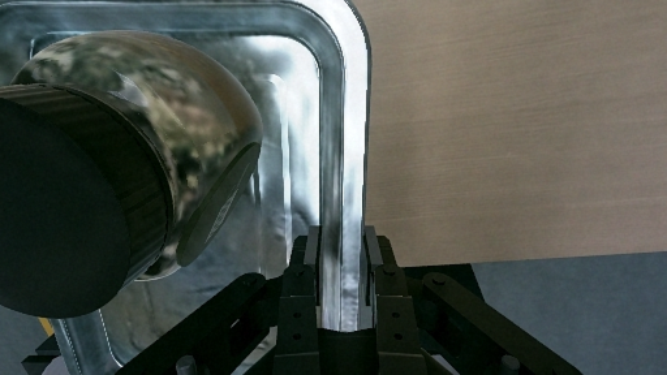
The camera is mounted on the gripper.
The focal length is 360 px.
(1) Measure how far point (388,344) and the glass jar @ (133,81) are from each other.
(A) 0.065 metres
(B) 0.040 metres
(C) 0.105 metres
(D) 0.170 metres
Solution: (C) 0.105 metres
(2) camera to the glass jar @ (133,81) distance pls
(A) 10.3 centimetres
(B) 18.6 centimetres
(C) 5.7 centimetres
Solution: (A) 10.3 centimetres
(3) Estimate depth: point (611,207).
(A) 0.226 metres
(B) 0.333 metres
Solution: (B) 0.333 metres
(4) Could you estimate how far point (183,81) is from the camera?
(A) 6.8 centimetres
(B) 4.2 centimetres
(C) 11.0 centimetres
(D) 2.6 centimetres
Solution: (C) 11.0 centimetres
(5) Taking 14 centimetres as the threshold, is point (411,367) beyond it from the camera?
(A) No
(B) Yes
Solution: (A) No
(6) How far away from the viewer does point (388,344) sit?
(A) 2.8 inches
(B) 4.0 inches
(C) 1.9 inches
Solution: (B) 4.0 inches
